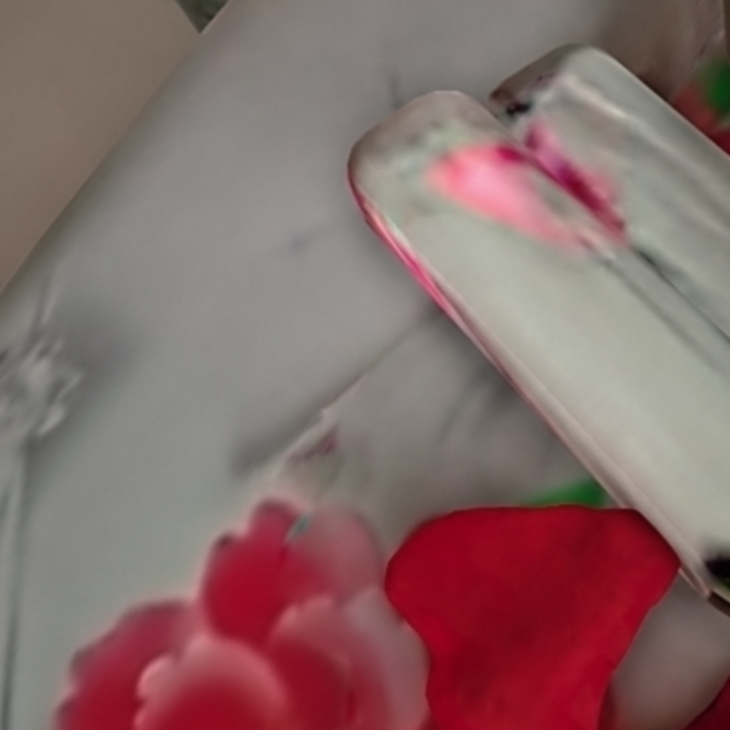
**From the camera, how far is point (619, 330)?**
0.169 m

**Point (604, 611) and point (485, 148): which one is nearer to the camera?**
point (604, 611)

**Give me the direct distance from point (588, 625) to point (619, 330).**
0.057 m

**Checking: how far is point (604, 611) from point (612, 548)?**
0.012 m

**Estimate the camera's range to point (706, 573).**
0.153 m

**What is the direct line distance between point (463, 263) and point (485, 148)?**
0.029 m

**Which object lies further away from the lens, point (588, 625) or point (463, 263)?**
point (463, 263)

